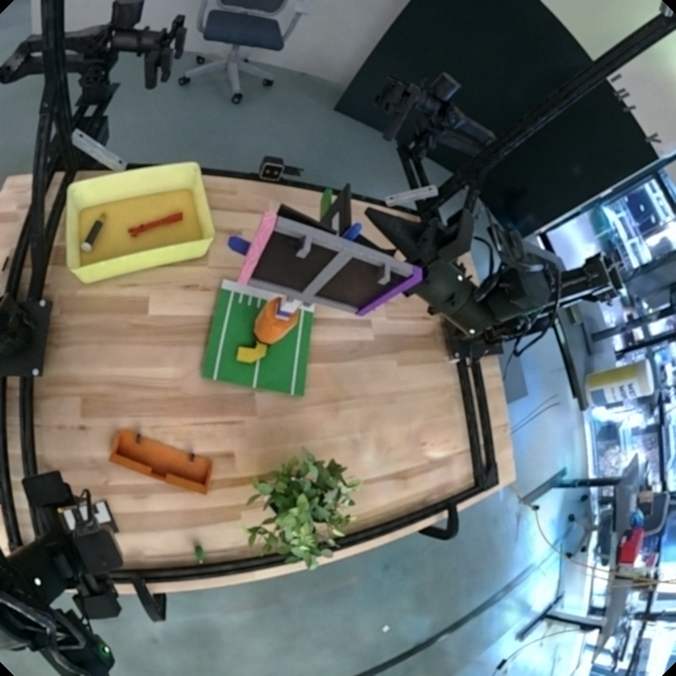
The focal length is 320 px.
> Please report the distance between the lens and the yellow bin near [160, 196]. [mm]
514
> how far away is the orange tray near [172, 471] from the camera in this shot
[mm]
409
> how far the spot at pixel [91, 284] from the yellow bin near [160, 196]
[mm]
217
